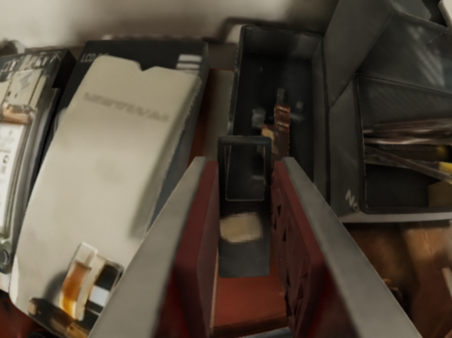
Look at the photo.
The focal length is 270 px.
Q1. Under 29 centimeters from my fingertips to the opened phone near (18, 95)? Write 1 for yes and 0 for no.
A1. 1

